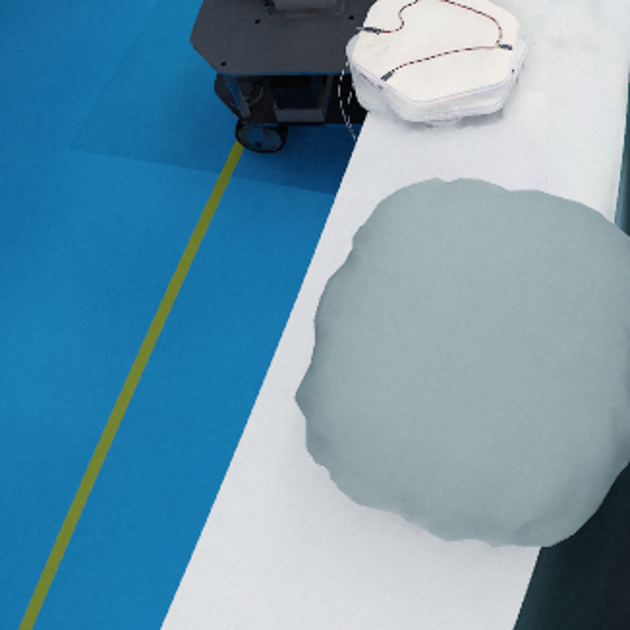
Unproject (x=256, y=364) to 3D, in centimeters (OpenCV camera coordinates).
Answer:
(-13.5, 11.3, 156.6)

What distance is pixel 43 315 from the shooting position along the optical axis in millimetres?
1739

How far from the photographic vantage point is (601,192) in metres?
0.774

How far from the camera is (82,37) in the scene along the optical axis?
219.8 centimetres

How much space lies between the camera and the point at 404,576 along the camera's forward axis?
65.0 cm

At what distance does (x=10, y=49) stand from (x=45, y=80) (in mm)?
318

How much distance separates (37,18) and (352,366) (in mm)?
2361

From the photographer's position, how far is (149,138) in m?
1.918

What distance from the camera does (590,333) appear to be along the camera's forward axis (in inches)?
22.04

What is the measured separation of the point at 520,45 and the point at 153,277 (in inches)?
44.91

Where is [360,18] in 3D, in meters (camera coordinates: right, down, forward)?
(0.110, -0.644, 1.400)

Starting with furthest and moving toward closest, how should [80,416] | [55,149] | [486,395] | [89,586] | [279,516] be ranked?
1. [55,149]
2. [80,416]
3. [89,586]
4. [279,516]
5. [486,395]

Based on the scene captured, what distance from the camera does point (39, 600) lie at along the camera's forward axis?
4.656 feet

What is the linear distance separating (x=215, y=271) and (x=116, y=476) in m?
0.556

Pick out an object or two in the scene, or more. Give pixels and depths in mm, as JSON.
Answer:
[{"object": "white board", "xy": [453, 80], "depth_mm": 830}]

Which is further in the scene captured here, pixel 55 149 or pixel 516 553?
pixel 55 149

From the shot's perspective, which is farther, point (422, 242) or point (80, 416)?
point (80, 416)

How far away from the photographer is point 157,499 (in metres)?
1.476
